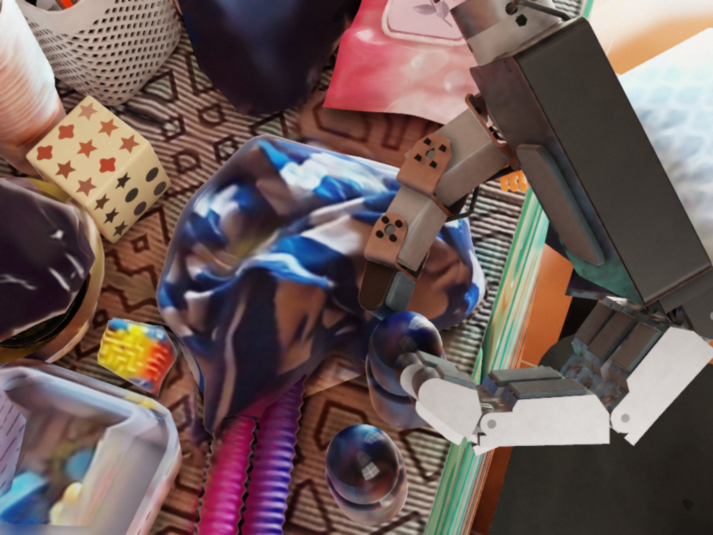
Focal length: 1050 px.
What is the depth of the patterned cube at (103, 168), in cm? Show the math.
Actual span ≈ 7.9 cm
Edge pixels: (58, 123), (146, 210)
Apparent span = √((146 - 58)² + (210 - 123)²) = 124 px
Distance = focal length · actual span / apparent span = 1050 · 7.9 / 124 = 66.9 cm
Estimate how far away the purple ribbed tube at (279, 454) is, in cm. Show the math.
Actual span ≈ 2.3 cm
Edge pixels: (254, 451), (293, 457)
Apparent span = √((293 - 254)² + (457 - 451)²) = 39 px
Distance = focal length · actual span / apparent span = 1050 · 2.3 / 39 = 61.9 cm
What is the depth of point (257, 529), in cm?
58.9
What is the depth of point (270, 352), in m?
0.596
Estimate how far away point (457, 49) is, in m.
0.679
